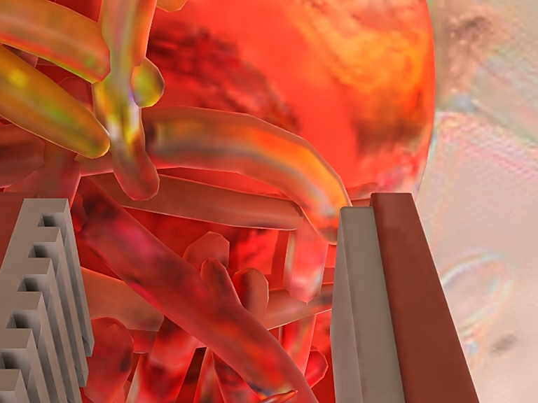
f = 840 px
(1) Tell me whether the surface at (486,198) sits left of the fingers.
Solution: nope
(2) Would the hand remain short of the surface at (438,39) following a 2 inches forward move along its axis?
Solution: yep
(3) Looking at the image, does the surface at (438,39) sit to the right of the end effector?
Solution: yep
